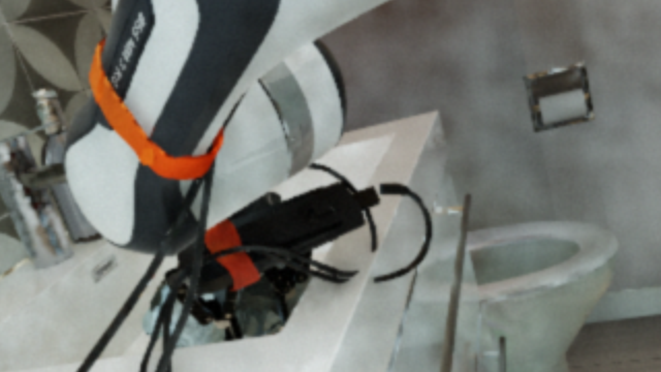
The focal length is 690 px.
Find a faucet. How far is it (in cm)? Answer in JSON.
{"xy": [46, 244], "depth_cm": 81.7}
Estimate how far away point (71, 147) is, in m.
0.39
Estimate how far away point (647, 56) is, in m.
1.75
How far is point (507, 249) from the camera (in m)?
1.70
